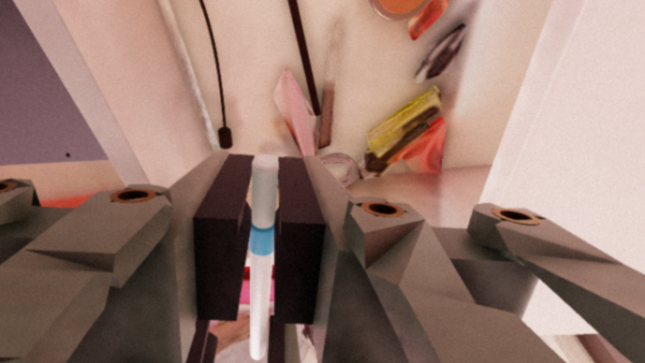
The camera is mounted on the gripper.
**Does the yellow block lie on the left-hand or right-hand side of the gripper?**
right

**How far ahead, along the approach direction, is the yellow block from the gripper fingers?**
184 mm

